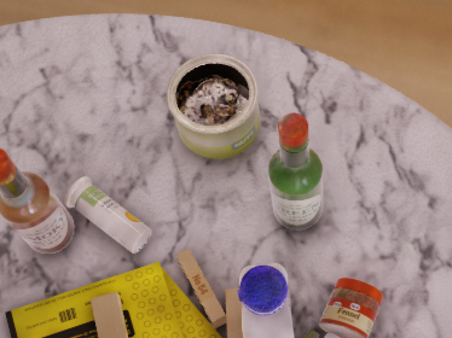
The range from the camera to the small white tube located at 103,219 is 91 cm.
The spice jar located at 357,309 and the green sauce bottle located at 284,175 sit about 14 cm from each other.
To fit around the green tub located at 206,74, the fingers should spread 8 cm.
